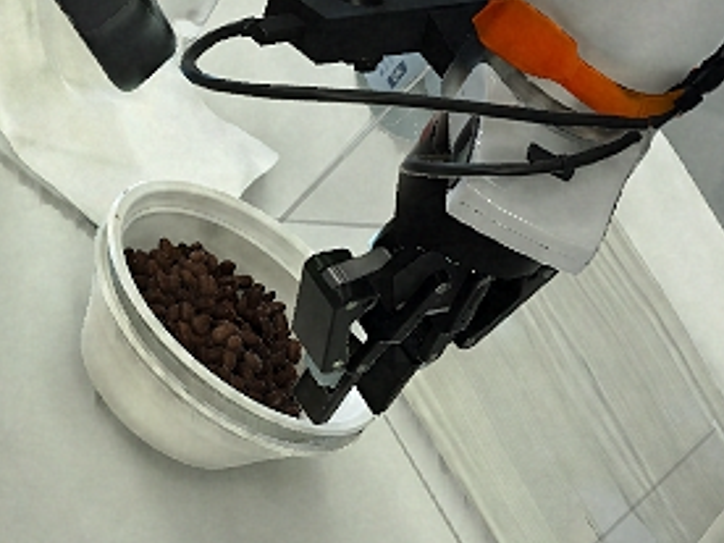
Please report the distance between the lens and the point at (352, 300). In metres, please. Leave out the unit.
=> 1.81
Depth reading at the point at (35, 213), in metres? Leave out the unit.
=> 2.03
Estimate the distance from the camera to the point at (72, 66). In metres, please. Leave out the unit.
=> 2.12
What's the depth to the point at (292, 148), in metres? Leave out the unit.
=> 2.22
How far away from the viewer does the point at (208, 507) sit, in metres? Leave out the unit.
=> 1.96
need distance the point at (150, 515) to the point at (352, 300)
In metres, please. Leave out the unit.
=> 0.18
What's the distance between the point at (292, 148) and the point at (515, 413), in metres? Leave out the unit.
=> 0.23
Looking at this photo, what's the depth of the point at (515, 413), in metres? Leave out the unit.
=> 2.07
